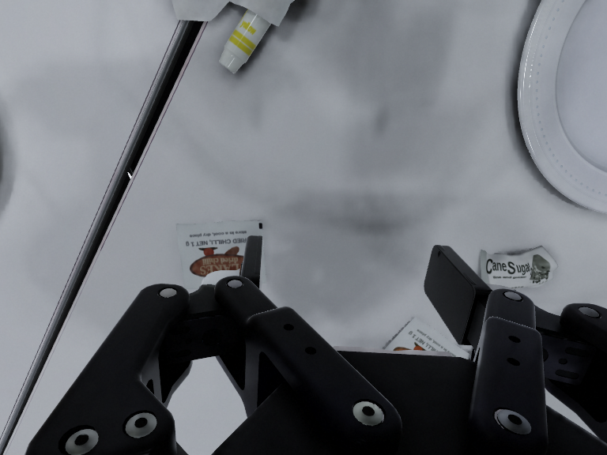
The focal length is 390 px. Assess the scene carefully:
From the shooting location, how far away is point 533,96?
0.815 feet

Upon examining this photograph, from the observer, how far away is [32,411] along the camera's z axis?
0.312 m

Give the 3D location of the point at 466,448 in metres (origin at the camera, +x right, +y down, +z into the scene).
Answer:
(0.029, 0.040, 0.074)

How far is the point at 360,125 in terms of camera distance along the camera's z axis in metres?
0.257

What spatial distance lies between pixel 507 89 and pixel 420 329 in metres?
0.176

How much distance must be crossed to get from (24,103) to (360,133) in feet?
0.705

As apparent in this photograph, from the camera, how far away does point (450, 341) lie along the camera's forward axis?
12.36 inches

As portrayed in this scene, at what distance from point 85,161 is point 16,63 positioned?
68 mm

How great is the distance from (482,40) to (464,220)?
4.49 inches

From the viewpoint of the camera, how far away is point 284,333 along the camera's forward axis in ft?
0.292

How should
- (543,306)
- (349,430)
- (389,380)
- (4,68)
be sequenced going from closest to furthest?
(349,430), (389,380), (4,68), (543,306)

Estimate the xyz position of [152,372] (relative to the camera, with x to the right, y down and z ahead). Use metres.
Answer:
(-0.035, 0.034, 0.090)

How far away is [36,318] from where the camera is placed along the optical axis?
0.935 feet

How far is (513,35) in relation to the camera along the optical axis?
0.247 meters

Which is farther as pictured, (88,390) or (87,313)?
(87,313)

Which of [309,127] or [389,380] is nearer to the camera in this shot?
[389,380]

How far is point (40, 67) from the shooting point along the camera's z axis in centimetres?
23.1
